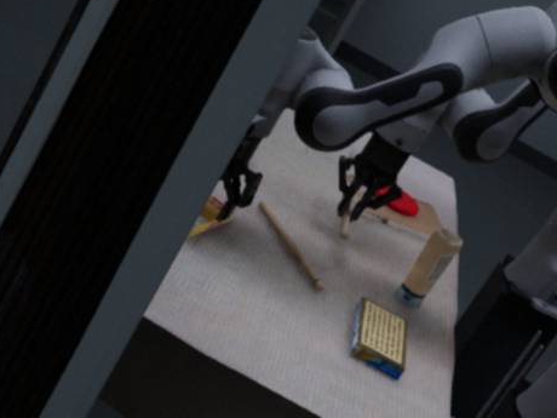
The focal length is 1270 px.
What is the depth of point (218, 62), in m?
1.301
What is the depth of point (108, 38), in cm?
174.4
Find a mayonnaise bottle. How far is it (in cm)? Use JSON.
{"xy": [436, 258], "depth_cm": 214.8}
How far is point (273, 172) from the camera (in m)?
2.395
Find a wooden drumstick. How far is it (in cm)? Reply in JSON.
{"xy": [311, 276], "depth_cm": 208.9}
